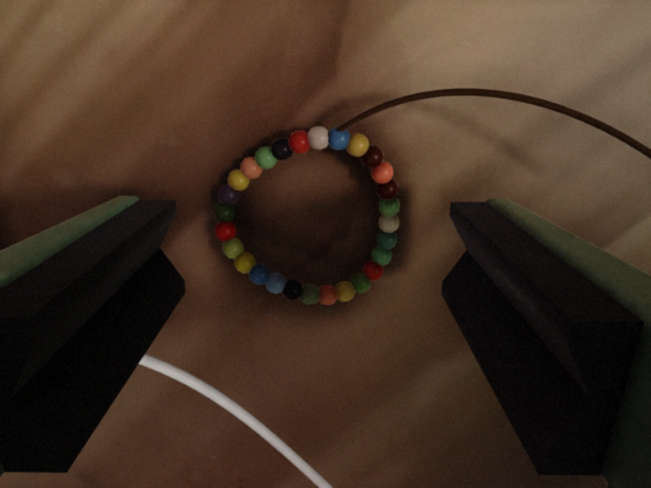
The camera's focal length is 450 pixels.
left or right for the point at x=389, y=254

For the point at x=389, y=254, it's right.

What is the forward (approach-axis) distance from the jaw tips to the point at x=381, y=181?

Around 1.0 centimetres forward.

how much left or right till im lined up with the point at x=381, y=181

Something like 1.6 centimetres right.

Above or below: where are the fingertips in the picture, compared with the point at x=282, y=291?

In the picture, the fingertips are above the point at x=282, y=291.

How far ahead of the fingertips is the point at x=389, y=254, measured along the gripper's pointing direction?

Approximately 1.2 centimetres.

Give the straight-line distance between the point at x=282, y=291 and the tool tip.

About 1.9 centimetres.

